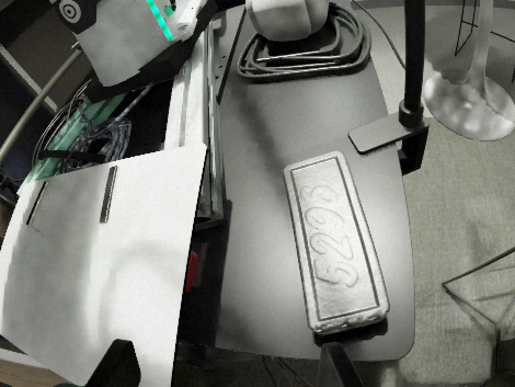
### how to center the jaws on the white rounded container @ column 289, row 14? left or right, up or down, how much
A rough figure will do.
3 in right / 10 in up

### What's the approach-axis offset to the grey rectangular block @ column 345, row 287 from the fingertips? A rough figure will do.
Around 2 in

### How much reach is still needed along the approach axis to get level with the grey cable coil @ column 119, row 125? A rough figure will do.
Around 10 in

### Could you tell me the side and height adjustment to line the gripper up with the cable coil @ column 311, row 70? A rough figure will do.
3 in right / 7 in up

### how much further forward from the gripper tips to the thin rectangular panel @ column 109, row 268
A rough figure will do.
Around 4 in

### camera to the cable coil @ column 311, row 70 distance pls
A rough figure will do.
Around 12 in

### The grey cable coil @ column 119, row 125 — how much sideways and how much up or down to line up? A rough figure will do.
6 in left / 4 in up

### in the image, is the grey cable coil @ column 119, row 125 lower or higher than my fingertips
Higher

